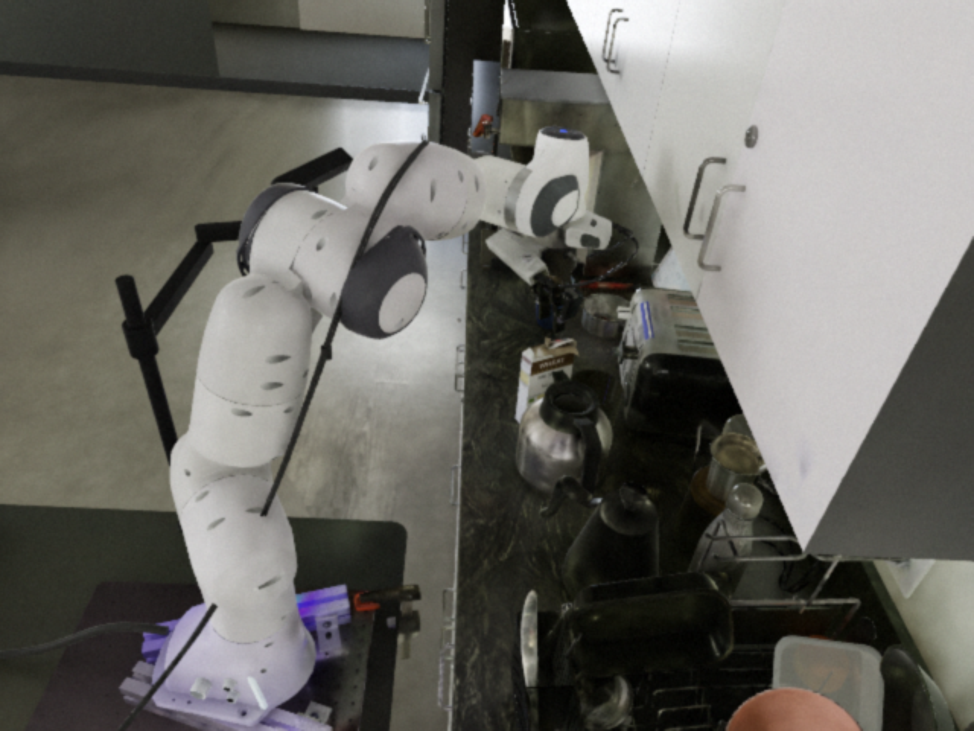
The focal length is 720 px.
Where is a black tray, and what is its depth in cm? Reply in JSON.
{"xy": [627, 619], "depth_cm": 89.5}
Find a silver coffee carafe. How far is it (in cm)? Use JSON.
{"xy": [562, 422], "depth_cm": 119.4}
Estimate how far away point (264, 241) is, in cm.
72.6
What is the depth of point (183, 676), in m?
0.968
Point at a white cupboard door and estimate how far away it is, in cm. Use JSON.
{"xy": [644, 29], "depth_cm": 129.2}
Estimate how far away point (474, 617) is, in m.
1.059
